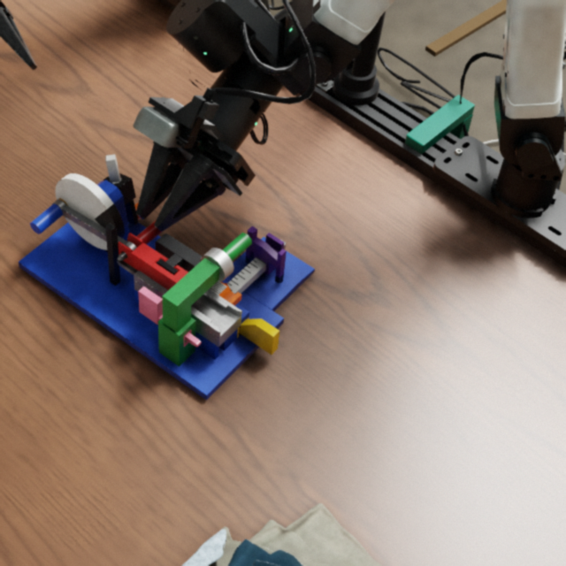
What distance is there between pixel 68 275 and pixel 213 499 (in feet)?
0.940

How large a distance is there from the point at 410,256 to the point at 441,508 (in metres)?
0.298

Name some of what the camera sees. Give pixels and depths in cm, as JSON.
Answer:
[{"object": "grey ring", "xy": [227, 263], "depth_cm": 104.3}, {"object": "green cylinder", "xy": [237, 247], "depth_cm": 106.1}, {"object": "yellow angular block", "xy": [271, 334], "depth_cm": 106.4}, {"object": "white disc", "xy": [79, 188], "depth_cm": 108.9}, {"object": "blue-handled silver bar", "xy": [54, 214], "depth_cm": 111.6}, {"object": "red slotted block", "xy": [146, 260], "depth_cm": 106.9}]

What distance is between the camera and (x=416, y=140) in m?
1.262

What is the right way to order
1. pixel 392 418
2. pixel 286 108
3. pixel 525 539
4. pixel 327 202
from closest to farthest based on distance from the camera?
pixel 525 539 → pixel 392 418 → pixel 327 202 → pixel 286 108

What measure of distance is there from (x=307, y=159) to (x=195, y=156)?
0.241m

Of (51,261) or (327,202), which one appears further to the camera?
(327,202)

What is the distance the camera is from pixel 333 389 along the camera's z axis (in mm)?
1083

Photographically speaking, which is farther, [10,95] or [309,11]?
[10,95]

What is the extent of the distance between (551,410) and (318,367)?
9.00 inches

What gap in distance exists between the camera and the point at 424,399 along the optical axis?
1084 mm

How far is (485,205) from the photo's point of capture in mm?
1222

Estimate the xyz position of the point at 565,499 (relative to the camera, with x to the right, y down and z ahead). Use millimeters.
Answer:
(258, 198, 1026)

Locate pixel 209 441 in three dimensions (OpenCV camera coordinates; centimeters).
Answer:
(-6.8, 14.7, 103.8)

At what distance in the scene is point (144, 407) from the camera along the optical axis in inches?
41.58

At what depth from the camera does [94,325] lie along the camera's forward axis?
1111 mm

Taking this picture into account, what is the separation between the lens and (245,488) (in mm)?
1010

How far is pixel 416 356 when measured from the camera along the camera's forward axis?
111.4 cm
